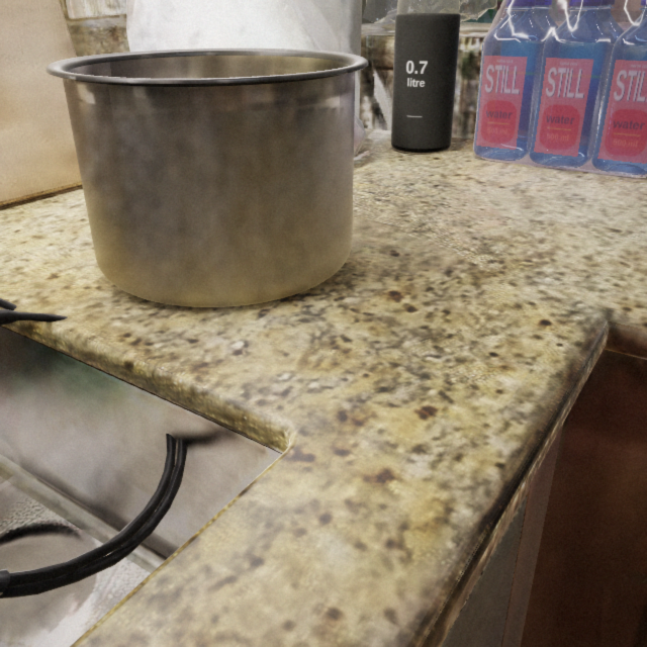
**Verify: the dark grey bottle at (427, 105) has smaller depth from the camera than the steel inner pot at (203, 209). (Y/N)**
N

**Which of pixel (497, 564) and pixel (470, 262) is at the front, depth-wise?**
pixel (497, 564)

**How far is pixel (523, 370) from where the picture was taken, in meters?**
0.323 m

